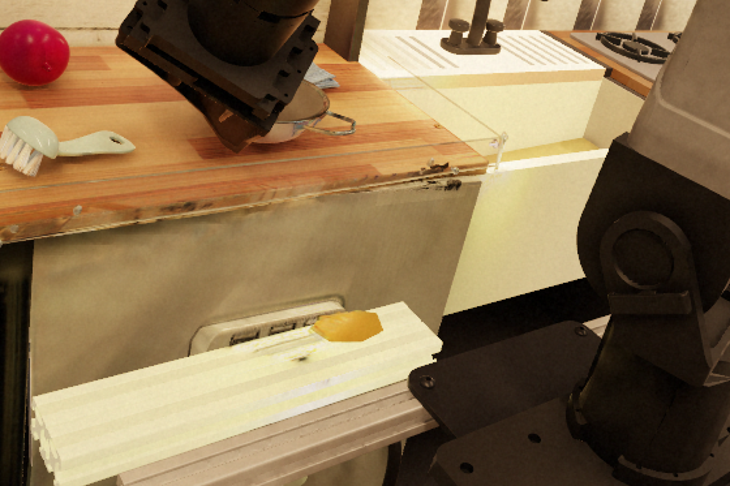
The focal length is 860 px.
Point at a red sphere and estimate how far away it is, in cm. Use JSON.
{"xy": [20, 56], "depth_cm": 57.5}
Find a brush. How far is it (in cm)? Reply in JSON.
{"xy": [17, 149], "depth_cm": 48.8}
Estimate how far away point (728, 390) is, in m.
0.36
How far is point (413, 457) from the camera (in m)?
1.05
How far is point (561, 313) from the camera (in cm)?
107.7
